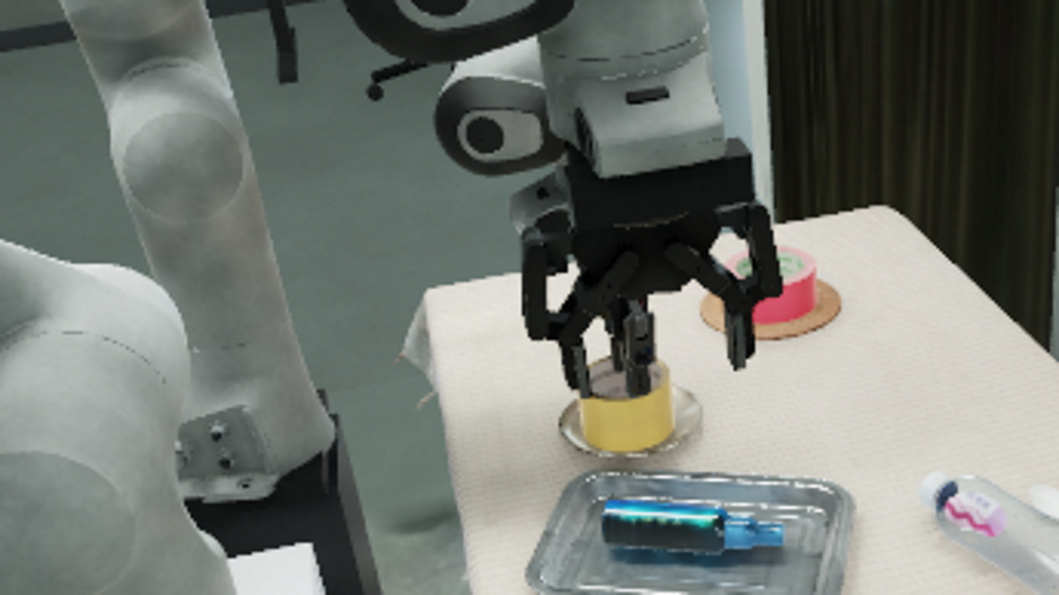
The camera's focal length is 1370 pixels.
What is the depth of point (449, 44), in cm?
64.5
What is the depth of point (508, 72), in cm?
110.1
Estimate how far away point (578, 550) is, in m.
1.18
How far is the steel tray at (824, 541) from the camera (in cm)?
117.2
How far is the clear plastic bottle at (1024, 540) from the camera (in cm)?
107.2
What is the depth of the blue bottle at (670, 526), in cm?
115.8
